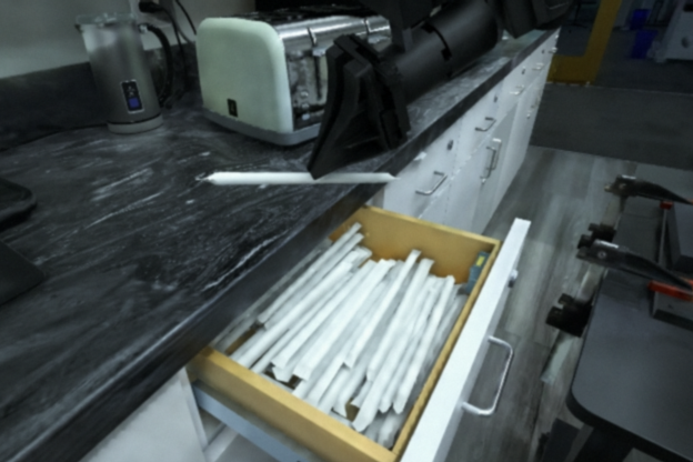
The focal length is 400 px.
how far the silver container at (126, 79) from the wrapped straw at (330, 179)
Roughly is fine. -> About 18 in.
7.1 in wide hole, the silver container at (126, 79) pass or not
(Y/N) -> Y
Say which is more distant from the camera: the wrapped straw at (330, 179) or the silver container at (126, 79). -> I'd go with the silver container.
